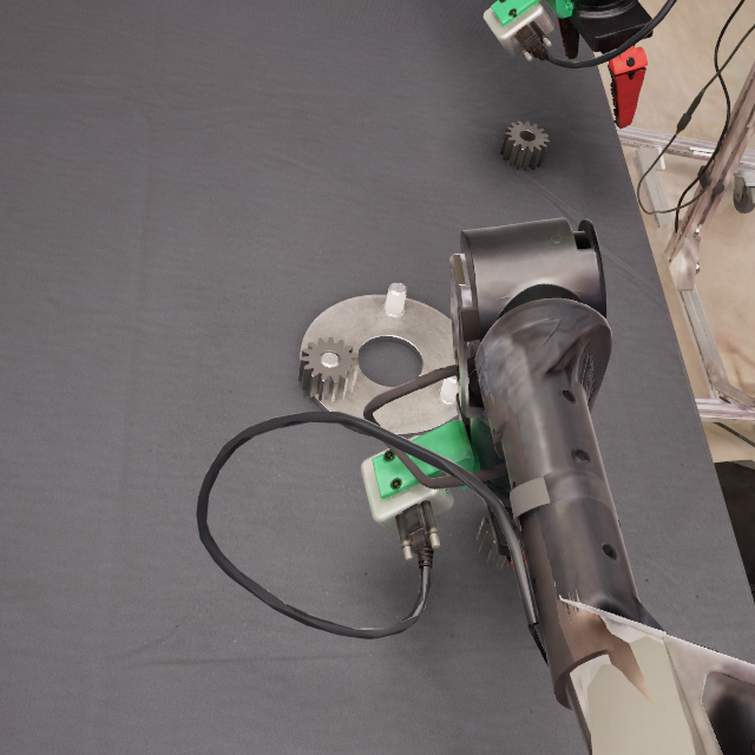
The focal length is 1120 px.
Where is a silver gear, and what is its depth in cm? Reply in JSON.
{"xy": [317, 373], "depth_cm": 81.3}
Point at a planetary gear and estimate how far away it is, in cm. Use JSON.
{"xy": [526, 155], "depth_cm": 104.7}
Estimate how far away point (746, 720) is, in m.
0.368
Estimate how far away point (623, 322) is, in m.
0.963
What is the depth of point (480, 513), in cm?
81.1
